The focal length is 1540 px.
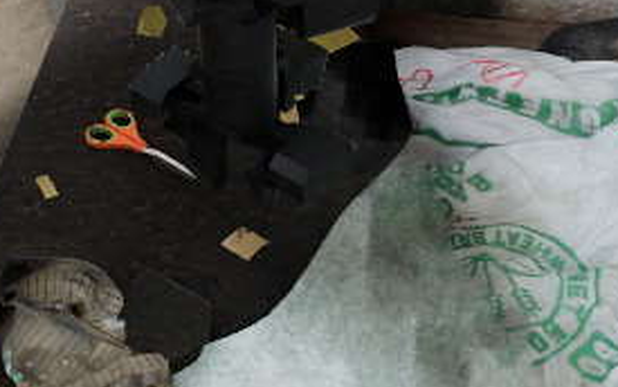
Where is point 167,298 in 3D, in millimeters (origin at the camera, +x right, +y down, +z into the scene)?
(-110, 81, 1202)

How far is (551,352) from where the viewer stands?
3.812ft

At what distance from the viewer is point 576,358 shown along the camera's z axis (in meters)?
1.158

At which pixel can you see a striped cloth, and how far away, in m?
(82,354), 1.152 m

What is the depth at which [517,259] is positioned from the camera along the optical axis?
4.018ft

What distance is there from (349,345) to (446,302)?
0.278 feet

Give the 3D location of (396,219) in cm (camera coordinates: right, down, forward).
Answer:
(7.2, 2.1, 126.1)

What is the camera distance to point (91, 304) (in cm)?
118.6

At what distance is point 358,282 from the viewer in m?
1.218

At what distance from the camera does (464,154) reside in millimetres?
1297

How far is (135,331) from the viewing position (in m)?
1.173

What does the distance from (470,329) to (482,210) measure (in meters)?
0.127

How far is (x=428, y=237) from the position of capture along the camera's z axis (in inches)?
49.20
